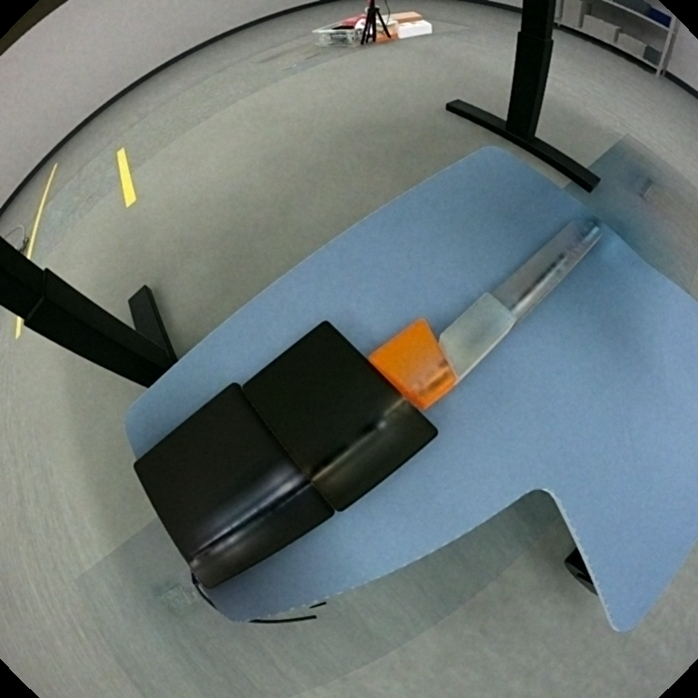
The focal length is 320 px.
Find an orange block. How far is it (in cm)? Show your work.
Position in the image: (427, 364)
Edges: (394, 337), (438, 398)
Span in pixels = sqrt((438 - 394)^2 + (398 - 337)^2) = 75 px
Real span ≈ 8.0 cm
Distance from the camera = focal length * real span / span in pixels = 320 * 8.0 / 75 = 34.1 cm
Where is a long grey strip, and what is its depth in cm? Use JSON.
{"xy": [519, 301], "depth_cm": 34.4}
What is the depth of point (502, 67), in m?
1.01
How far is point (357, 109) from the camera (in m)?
0.92
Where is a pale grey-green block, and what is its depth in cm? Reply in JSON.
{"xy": [490, 330], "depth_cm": 32.3}
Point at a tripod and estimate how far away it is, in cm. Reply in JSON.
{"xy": [373, 9], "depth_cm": 100.9}
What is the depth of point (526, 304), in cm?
34.1
